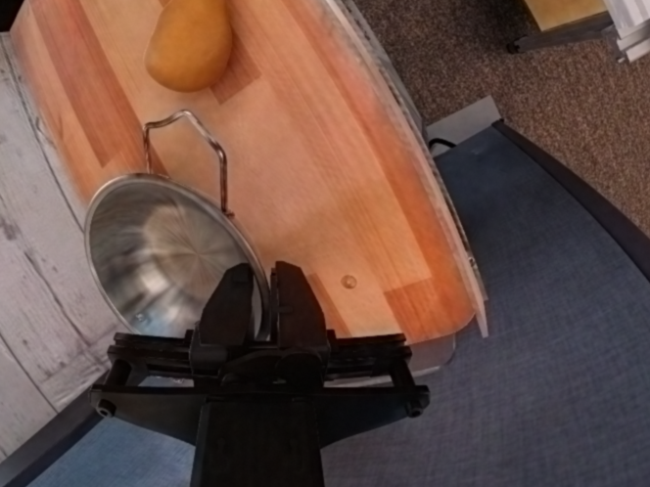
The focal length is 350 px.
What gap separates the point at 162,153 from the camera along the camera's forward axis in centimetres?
19.5

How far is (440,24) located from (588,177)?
0.432 m

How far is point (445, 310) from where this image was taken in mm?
190

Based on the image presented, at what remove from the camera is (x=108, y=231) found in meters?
0.145

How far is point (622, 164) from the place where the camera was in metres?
0.543

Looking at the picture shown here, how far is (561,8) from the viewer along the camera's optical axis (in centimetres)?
33.9

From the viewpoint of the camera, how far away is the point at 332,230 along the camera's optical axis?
187mm

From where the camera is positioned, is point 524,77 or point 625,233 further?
point 524,77

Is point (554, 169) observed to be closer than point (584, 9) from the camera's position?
Yes

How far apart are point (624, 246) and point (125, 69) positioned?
337mm

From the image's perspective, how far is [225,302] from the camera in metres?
0.110

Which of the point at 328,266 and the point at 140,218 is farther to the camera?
the point at 328,266

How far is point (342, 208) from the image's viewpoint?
17.9 centimetres

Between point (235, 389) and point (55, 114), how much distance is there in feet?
0.897

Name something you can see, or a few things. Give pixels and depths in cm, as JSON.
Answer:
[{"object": "chicken leg", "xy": [182, 52], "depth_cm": 13.0}]

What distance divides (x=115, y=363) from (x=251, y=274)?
0.190 feet

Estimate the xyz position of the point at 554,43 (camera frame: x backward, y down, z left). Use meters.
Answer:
(-0.310, -0.219, -0.290)

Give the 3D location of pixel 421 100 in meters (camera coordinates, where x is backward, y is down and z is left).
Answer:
(-0.615, -0.265, -0.193)
